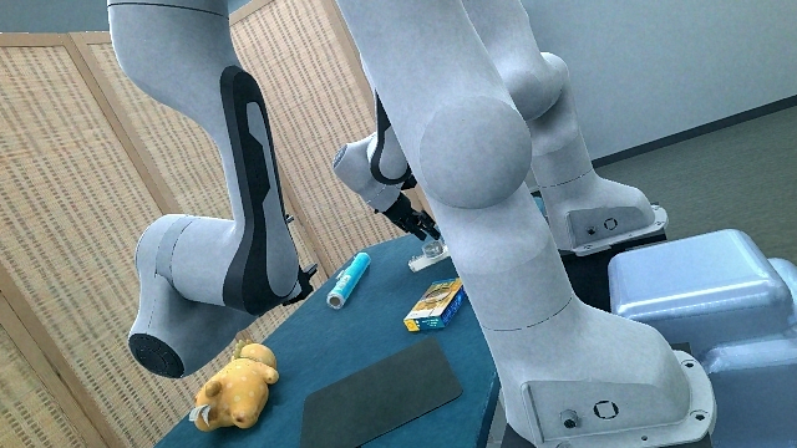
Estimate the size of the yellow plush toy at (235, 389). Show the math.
True span: about 17.8 cm
Edges: (216, 429), (258, 343)
Span in the image = sqrt((258 - 216)^2 + (429 - 343)^2) = 96 px
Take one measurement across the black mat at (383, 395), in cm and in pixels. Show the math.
True span: about 26.3 cm
Edges: (300, 436), (450, 364)
Span in the image = sqrt((450 - 300)^2 + (436 - 364)^2) = 166 px
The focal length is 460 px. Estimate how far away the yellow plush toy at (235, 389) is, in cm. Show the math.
Distance = focal length * true span / span in the image = 460 * 17.8 / 96 = 85.3 cm
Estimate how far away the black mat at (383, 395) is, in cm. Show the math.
Distance = focal length * true span / span in the image = 460 * 26.3 / 166 = 72.9 cm
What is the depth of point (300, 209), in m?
1.877
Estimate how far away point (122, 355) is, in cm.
117.1
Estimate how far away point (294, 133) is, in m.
1.785
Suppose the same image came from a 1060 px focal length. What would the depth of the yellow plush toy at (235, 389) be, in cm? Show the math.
Distance = focal length * true span / span in the image = 1060 * 17.8 / 96 = 196.5 cm
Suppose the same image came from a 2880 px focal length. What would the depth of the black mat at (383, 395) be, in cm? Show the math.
Distance = focal length * true span / span in the image = 2880 * 26.3 / 166 = 456.3 cm
